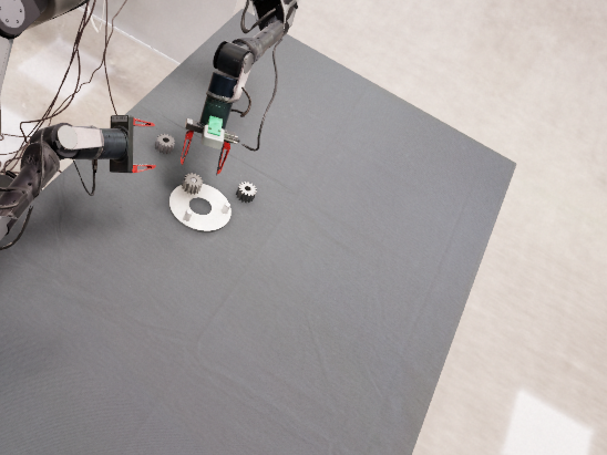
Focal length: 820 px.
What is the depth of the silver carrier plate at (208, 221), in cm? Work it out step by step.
Physical size: about 12.9 cm
Edge pixels: (169, 208), (230, 208)
Apparent size = 230 - 169 = 61 px
Depth = focal length * physical size / apparent size = 820 * 12.9 / 61 = 173.4 cm
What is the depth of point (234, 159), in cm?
192.8
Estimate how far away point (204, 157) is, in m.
1.90
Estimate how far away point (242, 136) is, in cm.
199.2
